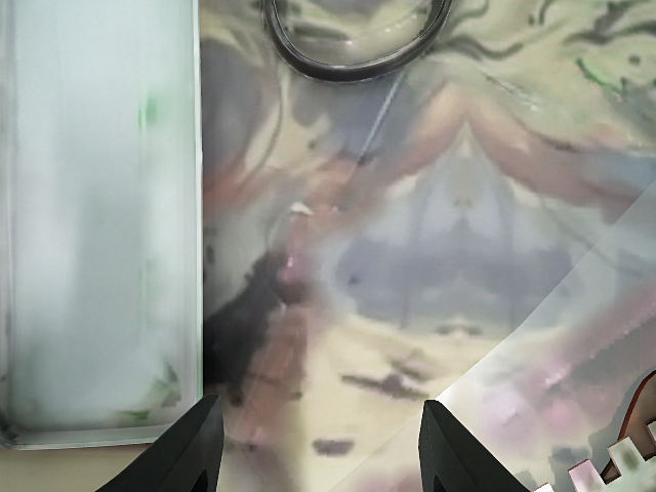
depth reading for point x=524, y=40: 0.206 m
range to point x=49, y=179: 0.183 m
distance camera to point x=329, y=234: 0.196 m
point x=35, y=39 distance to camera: 0.189 m
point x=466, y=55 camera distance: 0.204 m
